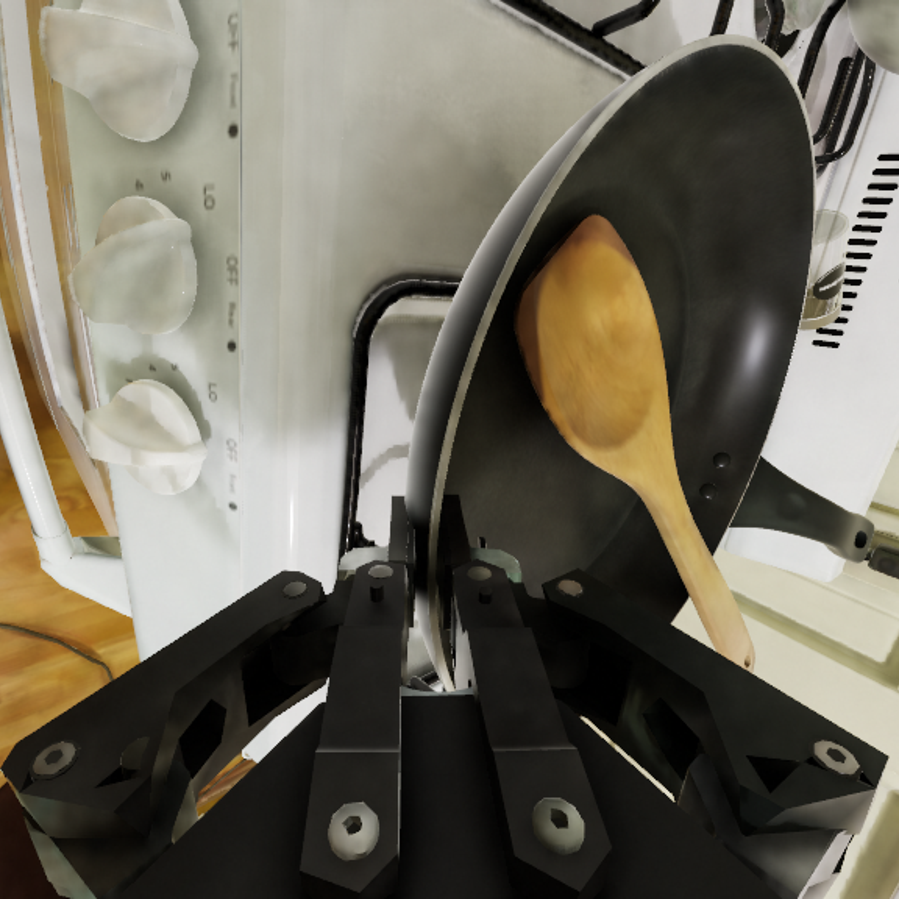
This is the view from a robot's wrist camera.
Does the wooden spoon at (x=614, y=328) lie closer than 5.9 centimetres to the tips of the claw? True or false?
false

The stove grate at (x=636, y=11): still ahead of the fingertips after they advance 8 centimetres in the direction they face? True or false?
true

Tell me the sideways offset of the stove grate at (x=636, y=11) relative to the end effector. (Unit: centimeters) Leave out the unit. Count left as positive.
-8.9

Tell me whether the jaws would still fall short of the knob at (x=110, y=55) once pushed 3.1 centimetres along their axis. True or false?
true

Shift needed to aim at the knob at (x=110, y=55), excluding any forward motion in centimeters? Leave out the unit. Count left and up as positive.
+10.0, +13.4

How far is the stove grate at (x=636, y=11) from the tool's pointing line, up or down, in the wrist camera image in centimeters? Leave out the unit. Use signs: + is up.
+16.5

